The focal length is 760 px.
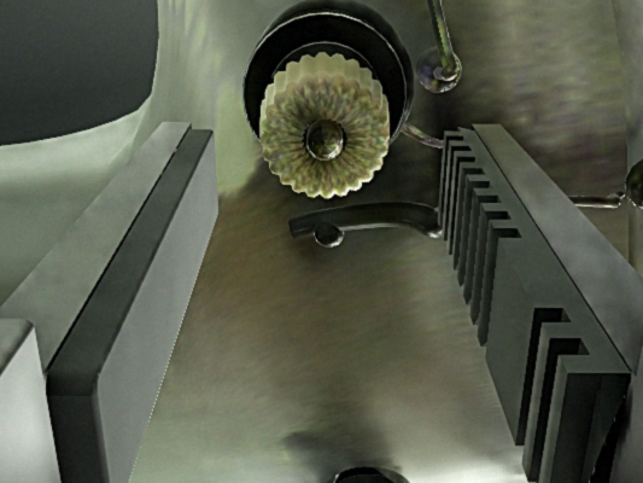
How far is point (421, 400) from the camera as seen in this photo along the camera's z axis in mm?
143

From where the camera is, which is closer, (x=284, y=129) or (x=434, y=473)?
(x=284, y=129)

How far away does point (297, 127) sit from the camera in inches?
3.84

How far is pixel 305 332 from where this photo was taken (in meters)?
0.14

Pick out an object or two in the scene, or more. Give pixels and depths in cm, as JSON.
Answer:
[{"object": "sewing machine tension knob", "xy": [350, 93], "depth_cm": 9.6}]

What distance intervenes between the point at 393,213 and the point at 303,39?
31 mm

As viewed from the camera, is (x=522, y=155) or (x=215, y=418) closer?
(x=522, y=155)

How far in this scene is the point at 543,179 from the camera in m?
0.08

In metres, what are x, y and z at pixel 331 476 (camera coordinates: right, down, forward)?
(0.002, 0.048, 0.155)

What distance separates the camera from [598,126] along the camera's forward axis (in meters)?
0.13

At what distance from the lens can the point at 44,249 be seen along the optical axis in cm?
14.4

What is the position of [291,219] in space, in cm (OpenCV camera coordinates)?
(-0.5, -0.4, 13.1)

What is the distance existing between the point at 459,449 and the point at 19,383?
12.2 cm

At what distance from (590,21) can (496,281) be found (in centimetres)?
7.6

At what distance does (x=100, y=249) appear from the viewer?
0.200ft

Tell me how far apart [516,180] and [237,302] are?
0.232 feet

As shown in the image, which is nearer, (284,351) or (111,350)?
(111,350)

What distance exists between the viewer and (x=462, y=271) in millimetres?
81
